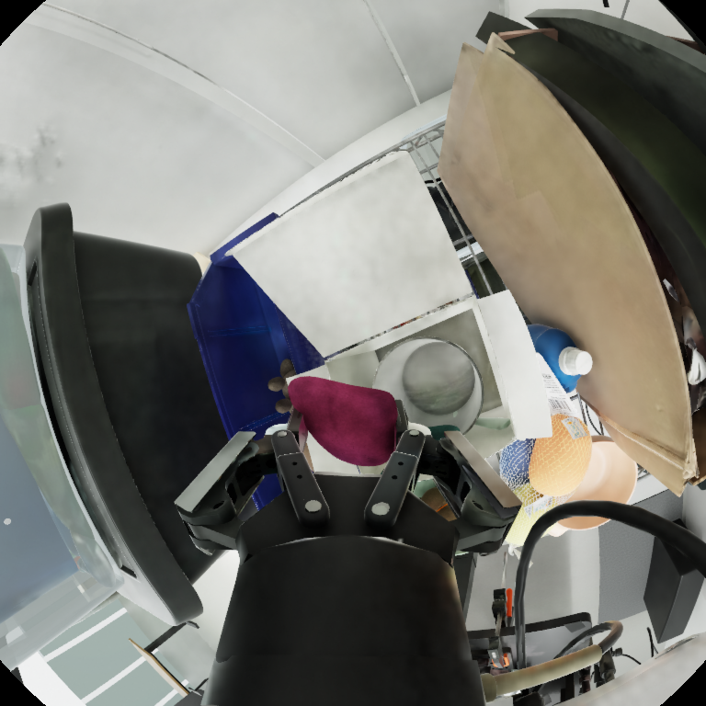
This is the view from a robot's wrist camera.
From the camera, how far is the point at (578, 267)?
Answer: approx. 18.4 centimetres
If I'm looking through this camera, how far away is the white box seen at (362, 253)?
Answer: approx. 21.0 centimetres
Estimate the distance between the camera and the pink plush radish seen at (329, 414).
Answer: approx. 17.2 centimetres
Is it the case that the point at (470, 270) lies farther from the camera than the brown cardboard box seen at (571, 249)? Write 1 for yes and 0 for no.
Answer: 1
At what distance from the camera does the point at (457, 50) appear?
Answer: approx. 70.8 centimetres
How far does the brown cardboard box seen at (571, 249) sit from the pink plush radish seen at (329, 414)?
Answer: approx. 19.8 centimetres
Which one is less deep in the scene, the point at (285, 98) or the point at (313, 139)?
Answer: the point at (285, 98)
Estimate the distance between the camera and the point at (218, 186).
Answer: approx. 102.8 centimetres
